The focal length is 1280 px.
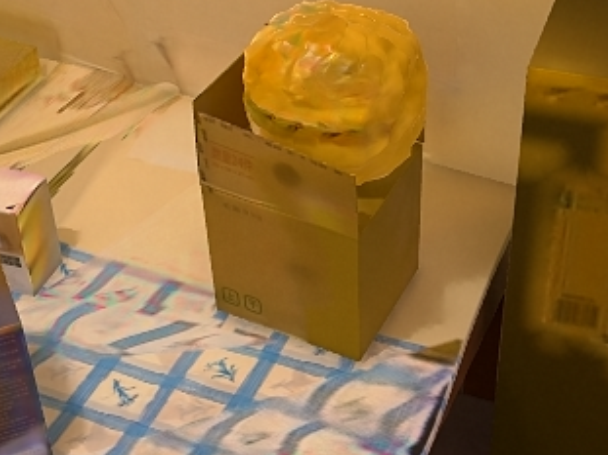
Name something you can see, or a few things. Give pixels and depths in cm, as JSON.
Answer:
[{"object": "brown carton", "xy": [290, 268], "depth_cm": 202.9}, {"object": "yellow bag", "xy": [323, 55], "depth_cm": 184.6}]

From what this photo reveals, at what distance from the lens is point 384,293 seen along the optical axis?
2105 mm

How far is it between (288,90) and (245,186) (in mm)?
178

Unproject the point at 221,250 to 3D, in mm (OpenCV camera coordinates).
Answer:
(-134, 39, 2091)

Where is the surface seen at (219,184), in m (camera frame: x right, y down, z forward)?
(-0.131, -0.067, 2.000)

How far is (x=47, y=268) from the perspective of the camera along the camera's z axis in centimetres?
225.8

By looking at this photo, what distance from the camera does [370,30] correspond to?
1.870 meters

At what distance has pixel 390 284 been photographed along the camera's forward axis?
2.121 metres

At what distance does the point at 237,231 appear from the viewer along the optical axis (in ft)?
6.702

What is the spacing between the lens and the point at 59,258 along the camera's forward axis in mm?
2293

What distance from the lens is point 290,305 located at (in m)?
2.082

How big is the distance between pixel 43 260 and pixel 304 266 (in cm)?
50.7

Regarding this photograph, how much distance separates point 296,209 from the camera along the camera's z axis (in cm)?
194.3

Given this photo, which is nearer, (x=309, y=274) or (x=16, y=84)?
(x=309, y=274)

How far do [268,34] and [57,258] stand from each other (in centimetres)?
63.0

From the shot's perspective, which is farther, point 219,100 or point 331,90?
point 219,100

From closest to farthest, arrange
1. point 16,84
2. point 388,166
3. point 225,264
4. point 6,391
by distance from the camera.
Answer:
1. point 6,391
2. point 388,166
3. point 225,264
4. point 16,84

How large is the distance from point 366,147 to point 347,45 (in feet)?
0.499
